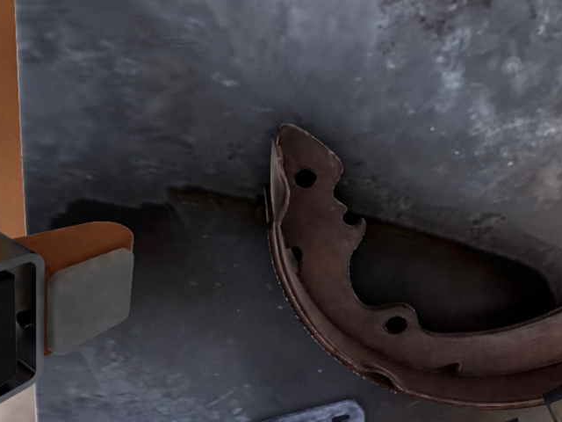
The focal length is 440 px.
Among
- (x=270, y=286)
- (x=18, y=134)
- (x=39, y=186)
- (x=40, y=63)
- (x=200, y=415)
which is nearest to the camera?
(x=40, y=63)

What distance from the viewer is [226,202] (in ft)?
0.679

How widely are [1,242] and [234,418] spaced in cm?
20.8

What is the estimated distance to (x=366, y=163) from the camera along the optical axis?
20.3cm

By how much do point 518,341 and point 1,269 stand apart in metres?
0.229

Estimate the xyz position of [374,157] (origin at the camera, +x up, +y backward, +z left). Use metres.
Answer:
(0.024, -0.203, -0.043)

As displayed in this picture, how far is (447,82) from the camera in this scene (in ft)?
0.626

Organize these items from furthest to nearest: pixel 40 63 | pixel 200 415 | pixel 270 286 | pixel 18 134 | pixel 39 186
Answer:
1. pixel 18 134
2. pixel 200 415
3. pixel 270 286
4. pixel 39 186
5. pixel 40 63

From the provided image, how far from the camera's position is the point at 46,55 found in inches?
6.94

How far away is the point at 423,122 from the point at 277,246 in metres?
0.087

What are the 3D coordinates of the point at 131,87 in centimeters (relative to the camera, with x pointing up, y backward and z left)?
(5.2, -18.3, 6.3)

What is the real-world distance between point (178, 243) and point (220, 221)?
24 mm

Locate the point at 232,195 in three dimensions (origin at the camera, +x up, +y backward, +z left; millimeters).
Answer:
(7, -206, 23)

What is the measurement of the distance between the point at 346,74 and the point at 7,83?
62.6 centimetres

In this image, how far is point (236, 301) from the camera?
0.754ft

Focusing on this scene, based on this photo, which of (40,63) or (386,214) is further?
(386,214)

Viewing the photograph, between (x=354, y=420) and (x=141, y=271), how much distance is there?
0.515 feet

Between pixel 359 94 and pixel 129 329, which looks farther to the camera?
pixel 129 329

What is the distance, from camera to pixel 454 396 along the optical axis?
21.6cm

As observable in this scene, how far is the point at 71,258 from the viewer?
0.105 metres

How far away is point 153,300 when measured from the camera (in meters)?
0.226

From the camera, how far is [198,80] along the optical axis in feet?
0.603

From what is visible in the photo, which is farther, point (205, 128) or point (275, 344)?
point (275, 344)
